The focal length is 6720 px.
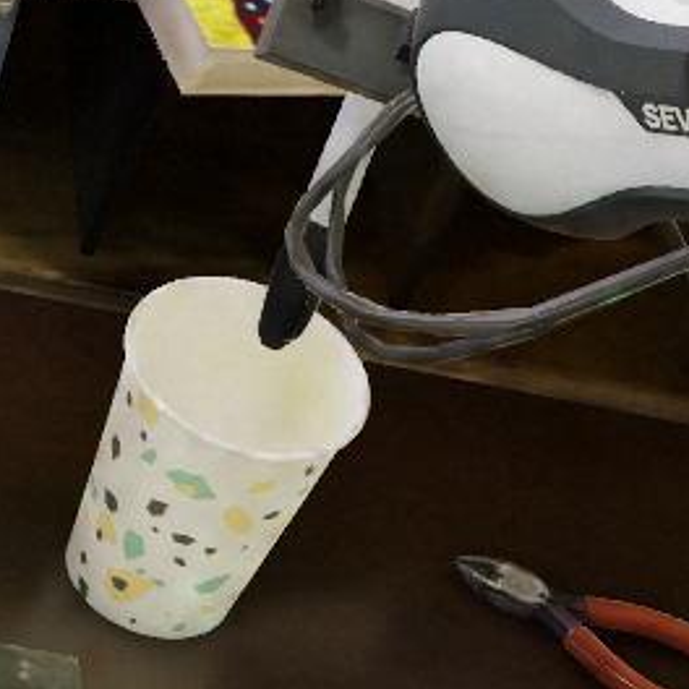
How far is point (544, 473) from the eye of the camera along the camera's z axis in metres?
2.52

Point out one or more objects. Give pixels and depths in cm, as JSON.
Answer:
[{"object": "patterned paper cup", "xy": [170, 458], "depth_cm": 231.6}, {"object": "red handled pliers", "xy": [525, 596], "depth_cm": 244.8}]

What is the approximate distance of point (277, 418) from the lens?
2.39 meters

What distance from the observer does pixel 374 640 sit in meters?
2.42

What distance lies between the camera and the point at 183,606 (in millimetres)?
2367

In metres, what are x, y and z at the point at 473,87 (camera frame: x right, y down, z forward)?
(0.037, -0.075, 1.951)

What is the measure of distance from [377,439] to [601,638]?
4.52 inches

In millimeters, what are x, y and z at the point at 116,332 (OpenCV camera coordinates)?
(-85, -4, 2490)

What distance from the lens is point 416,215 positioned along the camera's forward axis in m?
2.54

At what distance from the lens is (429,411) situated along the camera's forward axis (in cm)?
251.9

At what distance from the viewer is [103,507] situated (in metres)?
2.35

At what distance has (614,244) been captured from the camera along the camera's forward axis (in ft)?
8.60
